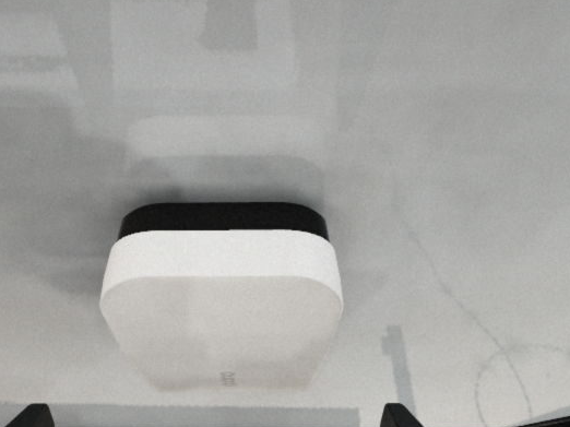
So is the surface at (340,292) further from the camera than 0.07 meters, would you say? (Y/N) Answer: Y
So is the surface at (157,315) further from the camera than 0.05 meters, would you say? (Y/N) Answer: Y
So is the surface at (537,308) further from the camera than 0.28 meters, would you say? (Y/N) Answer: N
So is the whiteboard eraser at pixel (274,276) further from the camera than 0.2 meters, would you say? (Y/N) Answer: N
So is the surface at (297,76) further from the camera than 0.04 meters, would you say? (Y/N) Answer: Y
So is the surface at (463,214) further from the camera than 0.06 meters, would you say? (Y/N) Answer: Y
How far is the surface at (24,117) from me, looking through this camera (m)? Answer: 0.085
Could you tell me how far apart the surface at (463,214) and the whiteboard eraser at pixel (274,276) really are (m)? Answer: 0.061
